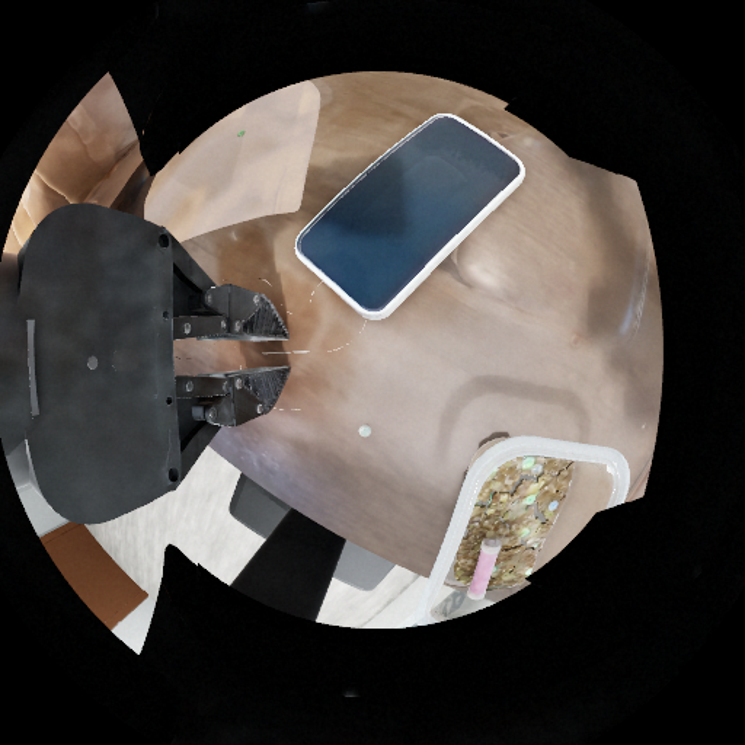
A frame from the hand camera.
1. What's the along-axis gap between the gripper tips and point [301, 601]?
141 mm
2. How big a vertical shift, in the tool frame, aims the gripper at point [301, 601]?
down by 400 mm
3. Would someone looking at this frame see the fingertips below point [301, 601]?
no
